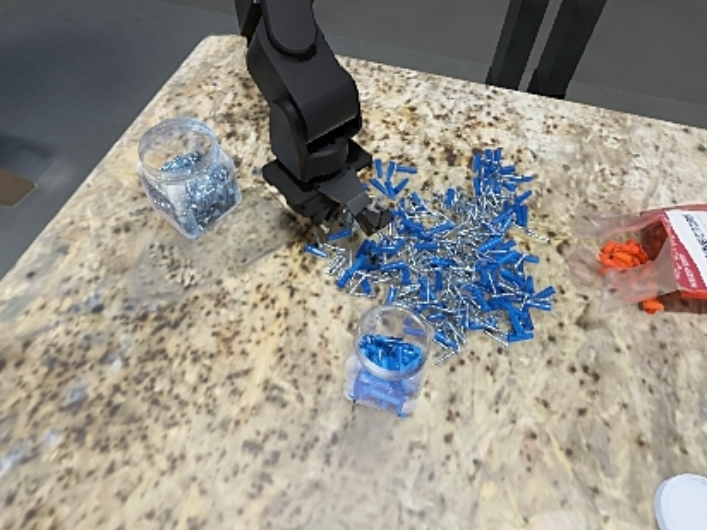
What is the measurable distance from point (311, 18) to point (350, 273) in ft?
0.894

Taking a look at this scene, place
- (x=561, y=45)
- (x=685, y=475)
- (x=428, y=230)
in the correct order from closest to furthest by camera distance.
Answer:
(x=685, y=475), (x=428, y=230), (x=561, y=45)

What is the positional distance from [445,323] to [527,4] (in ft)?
2.079

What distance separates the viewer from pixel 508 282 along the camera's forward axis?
1.891 ft

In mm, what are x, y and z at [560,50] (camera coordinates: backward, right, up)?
(-946, 384, 409)

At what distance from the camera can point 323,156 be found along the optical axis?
0.468 m

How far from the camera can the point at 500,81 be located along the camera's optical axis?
1013 millimetres

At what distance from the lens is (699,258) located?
0.541 m

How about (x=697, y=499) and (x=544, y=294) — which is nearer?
(x=697, y=499)

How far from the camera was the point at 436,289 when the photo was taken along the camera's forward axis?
577 mm

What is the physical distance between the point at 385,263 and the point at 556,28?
682 mm

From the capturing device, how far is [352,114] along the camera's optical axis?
0.457 m

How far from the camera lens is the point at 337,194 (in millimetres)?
499

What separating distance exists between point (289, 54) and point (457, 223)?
1.006ft

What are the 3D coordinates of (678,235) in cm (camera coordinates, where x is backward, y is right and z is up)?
(-55.1, 33.3, 3.6)

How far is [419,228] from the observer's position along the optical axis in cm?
60.3

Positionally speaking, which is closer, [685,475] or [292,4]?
[292,4]
